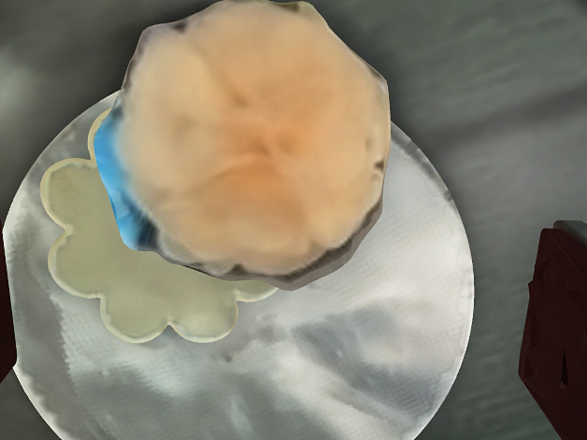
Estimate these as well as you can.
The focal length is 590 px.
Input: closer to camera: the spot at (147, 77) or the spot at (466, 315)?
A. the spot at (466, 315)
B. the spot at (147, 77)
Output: B
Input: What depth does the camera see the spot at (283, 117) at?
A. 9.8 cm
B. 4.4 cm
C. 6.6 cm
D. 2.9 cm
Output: A
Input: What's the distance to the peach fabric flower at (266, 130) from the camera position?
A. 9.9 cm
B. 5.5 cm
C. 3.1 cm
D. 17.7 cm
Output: A
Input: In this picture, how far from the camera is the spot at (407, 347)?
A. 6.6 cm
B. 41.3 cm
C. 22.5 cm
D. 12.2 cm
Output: D
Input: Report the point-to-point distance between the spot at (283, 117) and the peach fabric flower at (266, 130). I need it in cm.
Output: 0.4 cm
